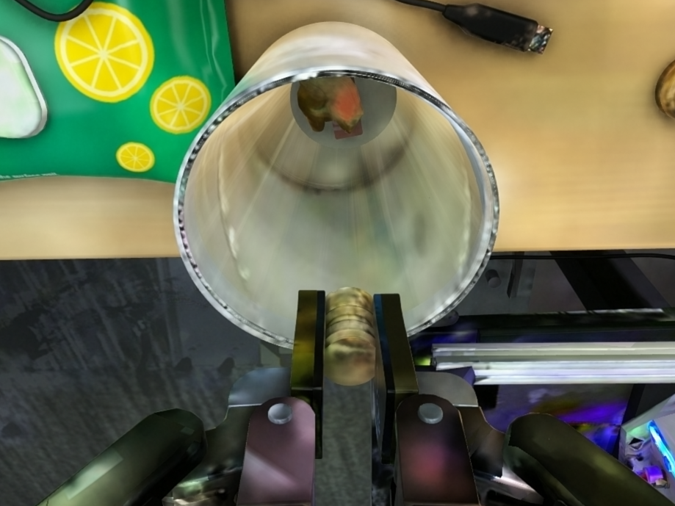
(1) what depth is the black usb cable seen at <512, 24> at
Solution: roughly 26.1 cm
(2) Measured from the camera, is the surface at <646, 377> farther than the surface at <377, 62>? (yes/no)
Solution: yes
(3) The surface at <391, 382> closer than 5 cm to the lens? (yes/no)
Solution: no
(4) Could you estimate how far the surface at <483, 502> is from the camera?
Solution: roughly 10.7 cm
(5) What's the z-distance of the surface at <634, 76> from the camera?
Solution: roughly 28.2 cm
